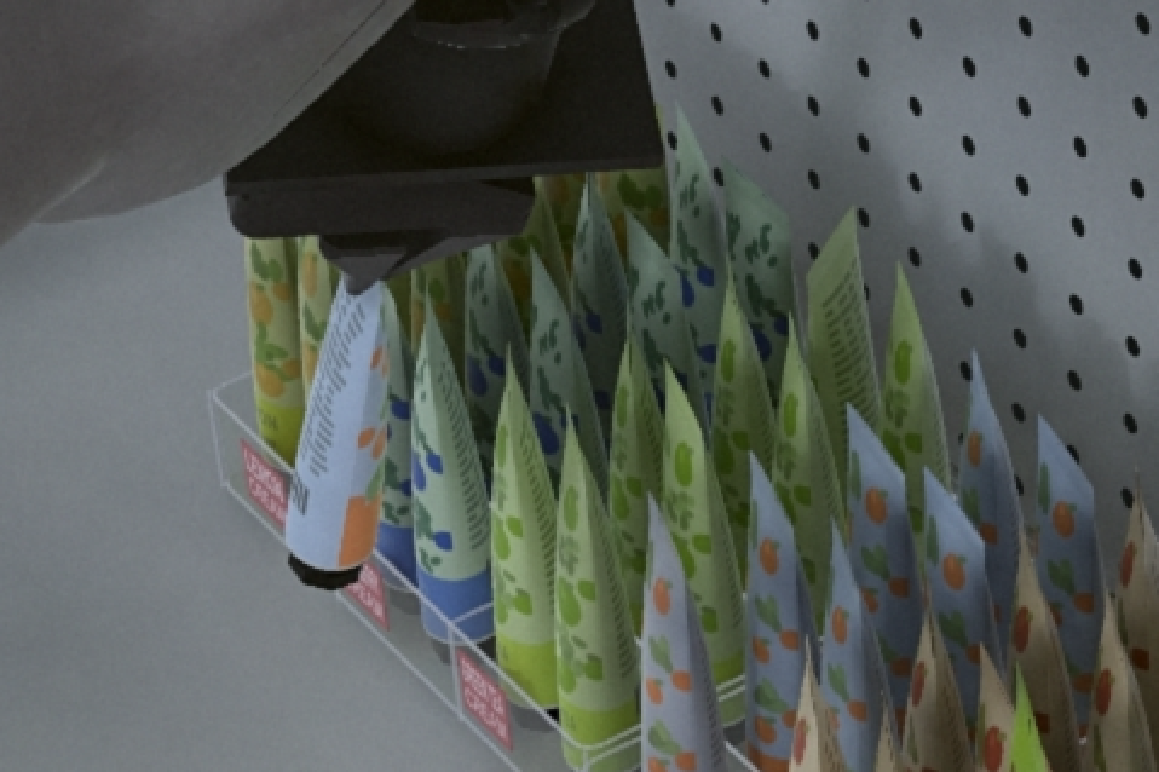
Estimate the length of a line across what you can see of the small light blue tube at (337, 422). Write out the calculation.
Physical size ≈ 2.1 cm
Edges: (305, 418), (387, 429)
Size in pixels = √((387 - 305)² + (429 - 418)²) = 83 px
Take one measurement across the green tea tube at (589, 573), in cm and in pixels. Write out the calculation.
Physical size ≈ 1.8 cm
Edges: (554, 575), (621, 573)
Size in pixels = √((621 - 554)² + (575 - 573)²) = 67 px
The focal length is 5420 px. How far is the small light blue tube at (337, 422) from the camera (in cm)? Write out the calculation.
Depth = focal length · physical size / size in pixels = 5420 · 2.1 / 83 = 137.1 cm
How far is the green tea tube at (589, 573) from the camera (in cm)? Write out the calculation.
Depth = focal length · physical size / size in pixels = 5420 · 1.8 / 67 = 145.6 cm
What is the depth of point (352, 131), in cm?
123.5
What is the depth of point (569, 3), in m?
1.16
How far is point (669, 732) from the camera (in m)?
1.41
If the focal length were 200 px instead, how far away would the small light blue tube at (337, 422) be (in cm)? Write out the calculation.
Depth = focal length · physical size / size in pixels = 200 · 2.1 / 83 = 5.1 cm
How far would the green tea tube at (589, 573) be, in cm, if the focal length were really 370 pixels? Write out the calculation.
Depth = focal length · physical size / size in pixels = 370 · 1.8 / 67 = 9.9 cm
